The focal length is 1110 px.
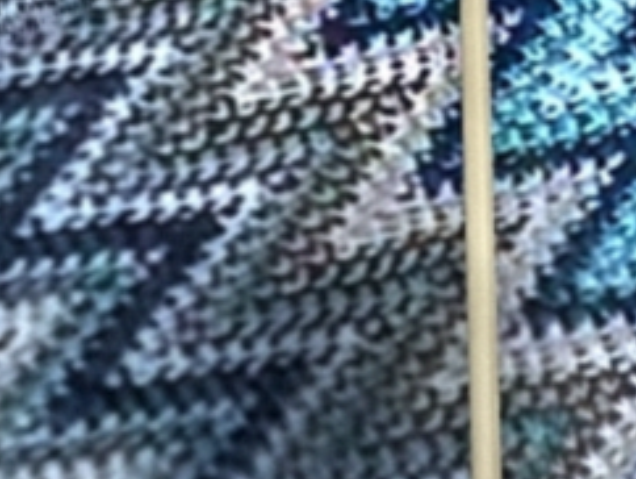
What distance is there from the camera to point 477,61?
24.6 centimetres

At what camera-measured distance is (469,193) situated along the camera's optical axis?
24.2 centimetres

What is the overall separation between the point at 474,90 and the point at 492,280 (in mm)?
43

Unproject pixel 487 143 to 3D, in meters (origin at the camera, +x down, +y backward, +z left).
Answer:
(-0.021, -0.243, -0.038)

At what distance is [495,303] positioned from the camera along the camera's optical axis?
0.782ft

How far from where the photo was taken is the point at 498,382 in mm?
236

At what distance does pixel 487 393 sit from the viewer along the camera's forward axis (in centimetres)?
23.4

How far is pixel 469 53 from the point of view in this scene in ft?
0.81

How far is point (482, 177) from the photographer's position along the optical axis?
0.24 m

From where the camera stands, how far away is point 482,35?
24.7 centimetres

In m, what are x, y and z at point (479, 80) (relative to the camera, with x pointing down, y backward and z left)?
(-0.036, -0.245, -0.036)
